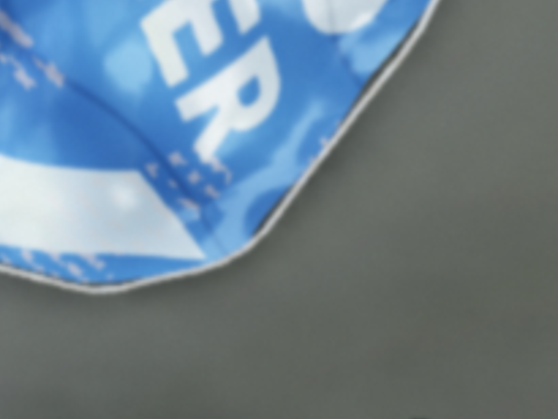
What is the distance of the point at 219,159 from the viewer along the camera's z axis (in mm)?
118

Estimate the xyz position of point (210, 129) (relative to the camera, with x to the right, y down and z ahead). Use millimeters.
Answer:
(-13, -14, 114)

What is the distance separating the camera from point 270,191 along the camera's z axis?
0.420 ft

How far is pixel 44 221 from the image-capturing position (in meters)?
0.115

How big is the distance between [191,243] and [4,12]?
0.054m

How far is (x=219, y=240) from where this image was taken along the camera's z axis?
0.128m

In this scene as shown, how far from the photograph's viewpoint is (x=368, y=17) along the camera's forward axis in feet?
0.399

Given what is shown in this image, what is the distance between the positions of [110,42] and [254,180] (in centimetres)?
3.9

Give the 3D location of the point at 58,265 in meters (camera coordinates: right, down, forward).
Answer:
(-0.044, 0.011, 0.121)

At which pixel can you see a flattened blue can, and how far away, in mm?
[240,17], 108 mm

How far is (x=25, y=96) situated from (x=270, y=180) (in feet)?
0.160

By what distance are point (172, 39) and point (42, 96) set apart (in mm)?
23

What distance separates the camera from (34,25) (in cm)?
9.9

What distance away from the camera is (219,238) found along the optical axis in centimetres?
12.8

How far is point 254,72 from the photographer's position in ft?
0.370
